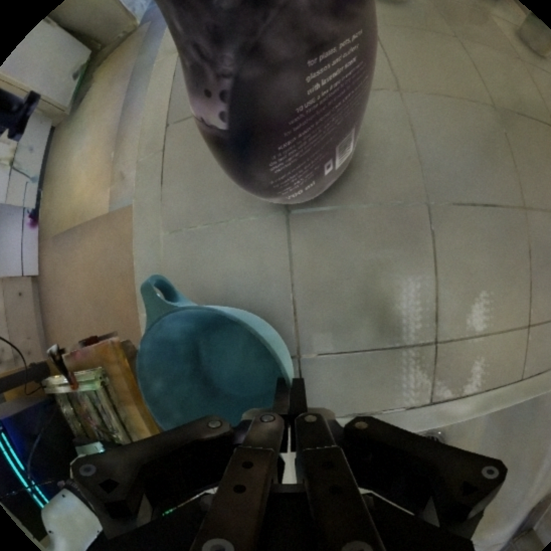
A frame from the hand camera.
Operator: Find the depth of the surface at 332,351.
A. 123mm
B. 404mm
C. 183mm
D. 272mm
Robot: C.
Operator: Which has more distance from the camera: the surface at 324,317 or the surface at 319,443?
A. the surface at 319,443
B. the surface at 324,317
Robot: B.
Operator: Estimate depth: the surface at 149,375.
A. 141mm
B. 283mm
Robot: A.
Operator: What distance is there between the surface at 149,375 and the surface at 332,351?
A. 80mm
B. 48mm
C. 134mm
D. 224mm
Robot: C.
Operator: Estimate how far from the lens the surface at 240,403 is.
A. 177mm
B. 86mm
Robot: A.
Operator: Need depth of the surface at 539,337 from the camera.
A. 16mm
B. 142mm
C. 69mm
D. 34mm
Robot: B.
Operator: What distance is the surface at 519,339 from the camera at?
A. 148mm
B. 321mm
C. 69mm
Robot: A.
